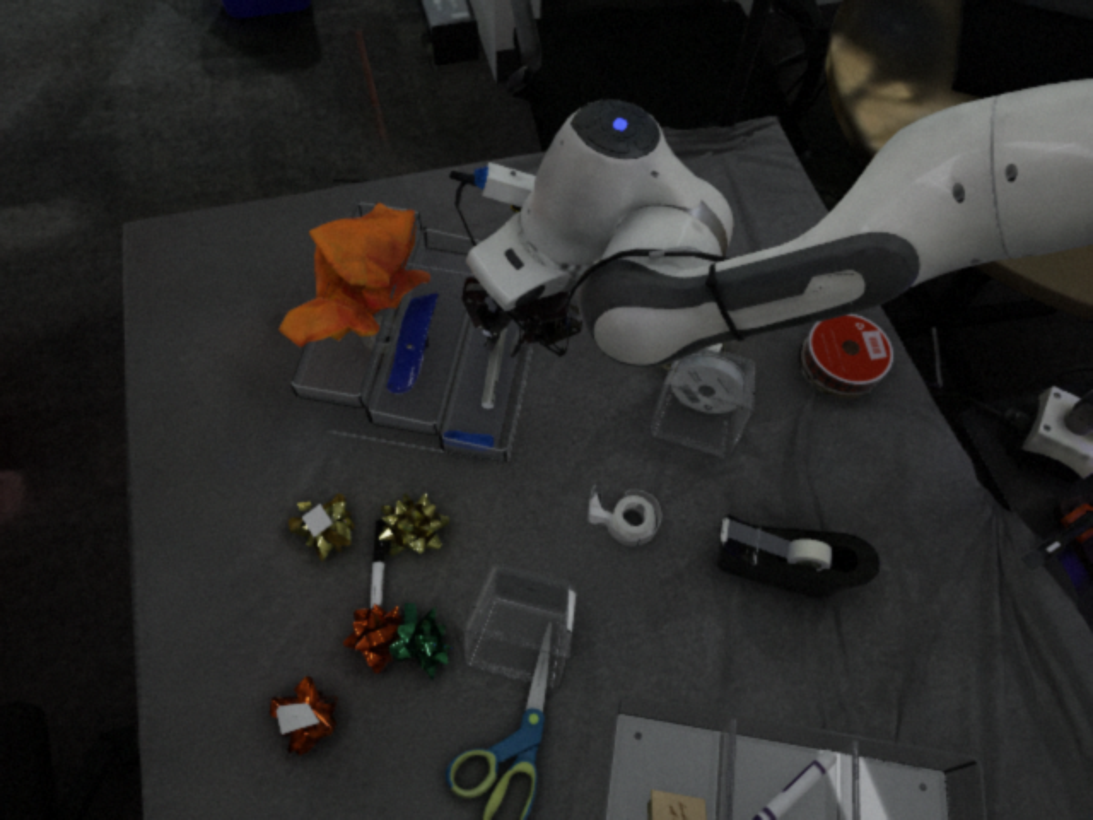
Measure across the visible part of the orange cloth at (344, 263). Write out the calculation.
Actual size ≈ 13.6 cm
Edges: (334, 220), (362, 336)
Apparent size = √((362 − 334)² + (336 − 220)²) = 119 px
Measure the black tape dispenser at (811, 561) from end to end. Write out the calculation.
Actual size ≈ 15.8 cm
Edges: (717, 547), (877, 572)
Apparent size = √((877 − 717)² + (572 − 547)²) = 162 px
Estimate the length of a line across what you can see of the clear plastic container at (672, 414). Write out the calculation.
Actual size ≈ 11.7 cm
Edges: (692, 447), (721, 350)
Apparent size = √((721 − 692)² + (447 − 350)²) = 101 px
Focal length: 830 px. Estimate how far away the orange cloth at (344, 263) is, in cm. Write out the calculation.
Depth = focal length × actual size ÷ apparent size = 830 × 13.6 ÷ 119 = 94.9 cm
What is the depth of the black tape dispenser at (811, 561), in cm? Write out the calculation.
Depth = focal length × actual size ÷ apparent size = 830 × 15.8 ÷ 162 = 81.0 cm
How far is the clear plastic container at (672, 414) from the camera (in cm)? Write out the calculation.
Depth = focal length × actual size ÷ apparent size = 830 × 11.7 ÷ 101 = 96.1 cm
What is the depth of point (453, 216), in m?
1.094
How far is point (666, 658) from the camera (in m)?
0.829
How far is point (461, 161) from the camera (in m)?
2.115
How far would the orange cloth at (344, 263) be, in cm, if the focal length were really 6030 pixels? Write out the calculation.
Depth = focal length × actual size ÷ apparent size = 6030 × 13.6 ÷ 119 = 689.1 cm
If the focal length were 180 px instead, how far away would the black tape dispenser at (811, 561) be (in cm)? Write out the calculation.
Depth = focal length × actual size ÷ apparent size = 180 × 15.8 ÷ 162 = 17.6 cm
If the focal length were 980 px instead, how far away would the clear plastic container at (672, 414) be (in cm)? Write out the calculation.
Depth = focal length × actual size ÷ apparent size = 980 × 11.7 ÷ 101 = 113.5 cm
